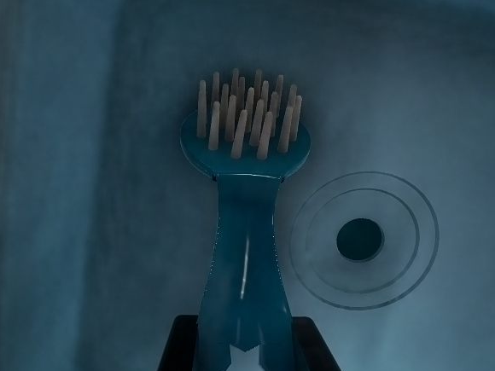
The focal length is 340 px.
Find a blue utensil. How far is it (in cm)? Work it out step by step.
Position in the image: (229, 150)
Opposite edges: (245, 101), (245, 353)
Size in pixels = 353 - 101 = 252 px
Physical size ~ 6.8 cm
Depth = focal length * physical size / size in pixels = 340 * 6.8 / 252 = 9.2 cm
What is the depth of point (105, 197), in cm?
12.3
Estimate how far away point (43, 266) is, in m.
0.09
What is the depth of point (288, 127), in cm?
9.0
